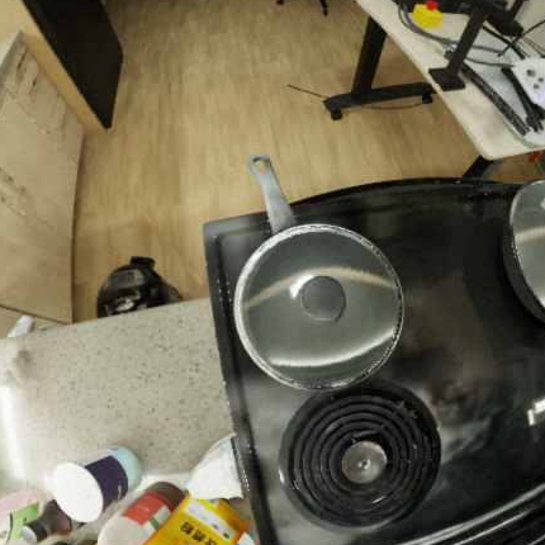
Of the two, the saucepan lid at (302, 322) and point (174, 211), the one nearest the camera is the saucepan lid at (302, 322).
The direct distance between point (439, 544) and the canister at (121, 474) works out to 48 cm.
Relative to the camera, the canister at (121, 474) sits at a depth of 40 cm.
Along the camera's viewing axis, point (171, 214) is 155 cm out.
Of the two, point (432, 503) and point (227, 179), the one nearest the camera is point (432, 503).
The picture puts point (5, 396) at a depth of 50 cm.
